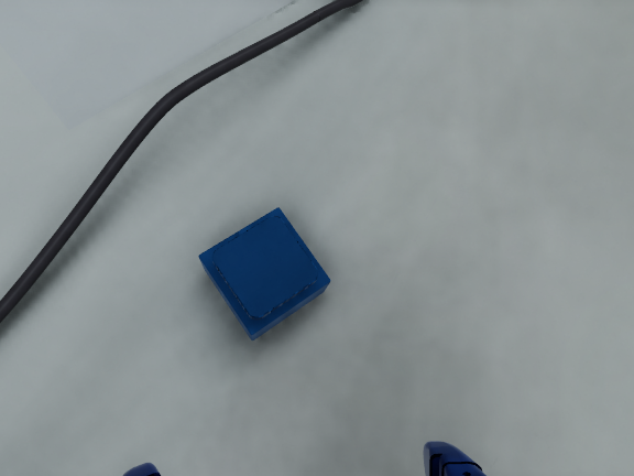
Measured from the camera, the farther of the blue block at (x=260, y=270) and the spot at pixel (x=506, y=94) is the spot at pixel (x=506, y=94).
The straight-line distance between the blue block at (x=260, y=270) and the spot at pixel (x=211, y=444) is 61 millimetres.
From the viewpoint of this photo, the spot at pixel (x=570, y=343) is 190 millimetres away.
